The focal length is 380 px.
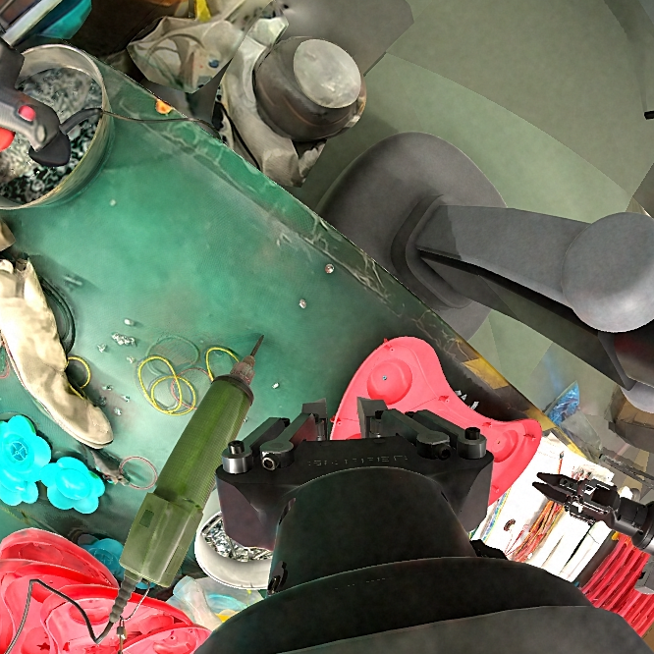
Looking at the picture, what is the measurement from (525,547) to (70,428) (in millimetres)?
762

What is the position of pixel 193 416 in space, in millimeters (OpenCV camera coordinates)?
(-106, 71, 284)

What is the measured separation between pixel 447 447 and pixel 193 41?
0.664 metres

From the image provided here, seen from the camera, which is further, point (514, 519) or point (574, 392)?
point (574, 392)

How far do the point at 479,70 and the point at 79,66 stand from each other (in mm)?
1397

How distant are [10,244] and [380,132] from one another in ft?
3.482

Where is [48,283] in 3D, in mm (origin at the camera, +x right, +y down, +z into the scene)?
(-266, -43, 293)

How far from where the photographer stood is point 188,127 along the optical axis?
31.0 cm

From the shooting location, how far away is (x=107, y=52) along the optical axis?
415 millimetres

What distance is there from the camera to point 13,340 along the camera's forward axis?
269 millimetres

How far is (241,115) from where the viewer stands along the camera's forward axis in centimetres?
54.4

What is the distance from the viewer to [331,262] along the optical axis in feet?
1.246

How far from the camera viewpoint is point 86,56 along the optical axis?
0.692ft

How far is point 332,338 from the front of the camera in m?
0.396

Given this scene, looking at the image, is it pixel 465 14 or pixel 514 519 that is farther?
pixel 465 14

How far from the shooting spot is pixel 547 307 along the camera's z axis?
43.1 centimetres

